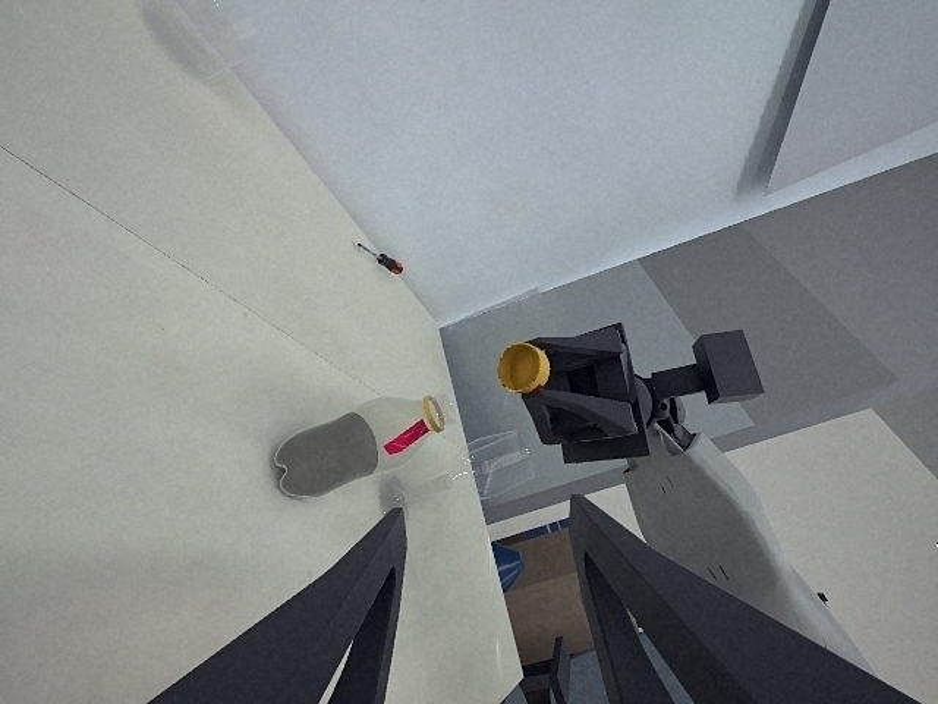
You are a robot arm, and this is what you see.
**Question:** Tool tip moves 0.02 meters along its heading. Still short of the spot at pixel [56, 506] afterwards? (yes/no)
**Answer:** Yes.

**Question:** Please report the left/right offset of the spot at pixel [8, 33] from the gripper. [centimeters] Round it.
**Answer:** left 31

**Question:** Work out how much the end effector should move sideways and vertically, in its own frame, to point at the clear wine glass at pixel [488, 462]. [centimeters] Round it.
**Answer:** right 1; down 16

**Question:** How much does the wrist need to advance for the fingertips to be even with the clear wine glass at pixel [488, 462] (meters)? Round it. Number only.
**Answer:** 0.26

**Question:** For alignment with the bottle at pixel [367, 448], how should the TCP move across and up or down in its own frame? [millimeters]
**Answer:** left 84; down 78

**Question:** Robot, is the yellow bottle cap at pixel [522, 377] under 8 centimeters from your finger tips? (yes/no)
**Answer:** No.

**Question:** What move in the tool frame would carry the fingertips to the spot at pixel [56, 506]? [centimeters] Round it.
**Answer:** left 20; down 5; forward 5

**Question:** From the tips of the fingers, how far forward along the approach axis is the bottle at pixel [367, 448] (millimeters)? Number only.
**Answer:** 153

